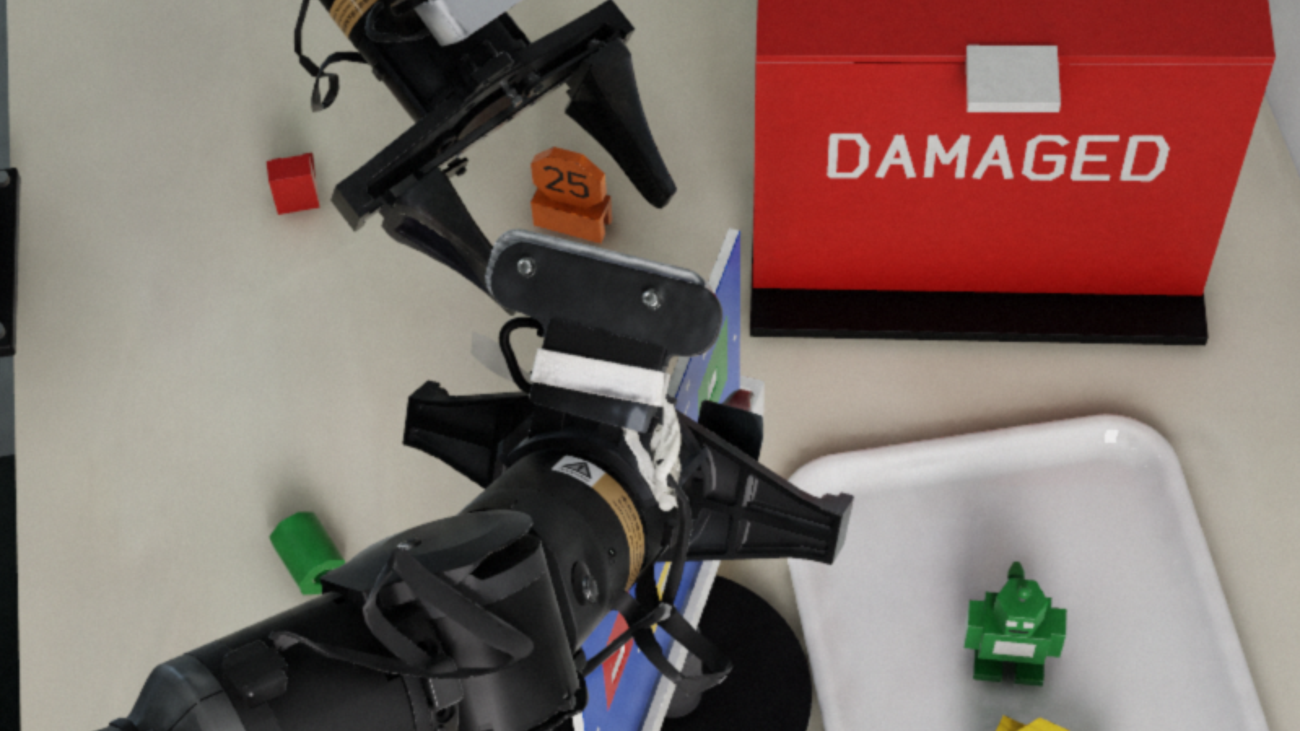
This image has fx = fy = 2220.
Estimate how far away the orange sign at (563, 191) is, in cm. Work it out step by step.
Real size ≈ 4.2 cm
Edges: (535, 184), (611, 203)
Size in pixels = √((611 - 535)² + (203 - 184)²) = 78 px
Distance from the camera = focal length · real size / size in pixels = 2220 · 4.2 / 78 = 119.5 cm
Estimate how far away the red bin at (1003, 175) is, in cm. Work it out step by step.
Real size ≈ 23.0 cm
Edges: (754, 144), (1246, 153)
Size in pixels = √((1246 - 754)² + (153 - 144)²) = 492 px
Distance from the camera = focal length · real size / size in pixels = 2220 · 23.0 / 492 = 103.8 cm
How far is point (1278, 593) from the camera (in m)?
1.062
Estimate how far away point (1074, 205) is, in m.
1.093
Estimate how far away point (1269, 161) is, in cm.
119.6
